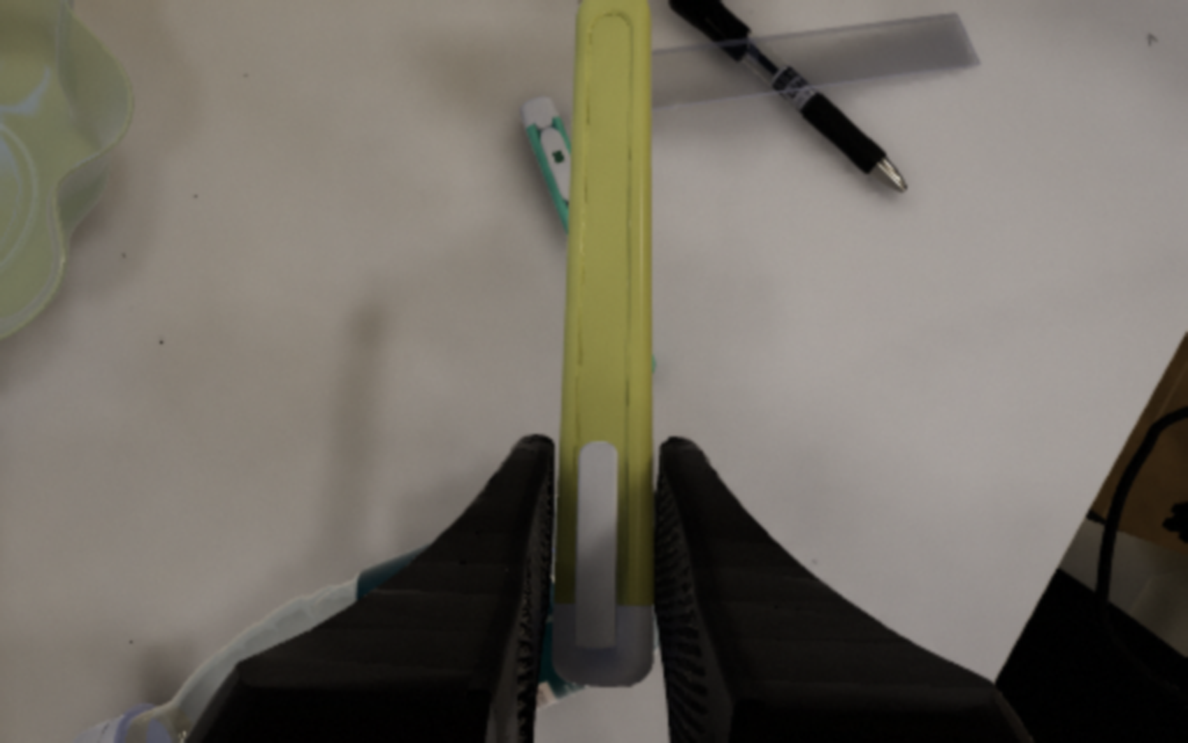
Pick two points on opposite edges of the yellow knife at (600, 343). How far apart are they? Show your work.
Physical span ≈ 1.4 cm
Edge pixels: (564, 343), (652, 343)
Span in pixels = 652 - 564 = 88 px
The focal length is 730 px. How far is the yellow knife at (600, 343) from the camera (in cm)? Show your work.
Distance from the camera = focal length * physical span / span in pixels = 730 * 1.4 / 88 = 11.6 cm
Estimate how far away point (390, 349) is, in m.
0.29
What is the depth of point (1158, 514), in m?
1.02
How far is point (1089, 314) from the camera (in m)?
0.30
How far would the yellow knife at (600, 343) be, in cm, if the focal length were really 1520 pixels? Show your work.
Distance from the camera = focal length * physical span / span in pixels = 1520 * 1.4 / 88 = 24.2 cm
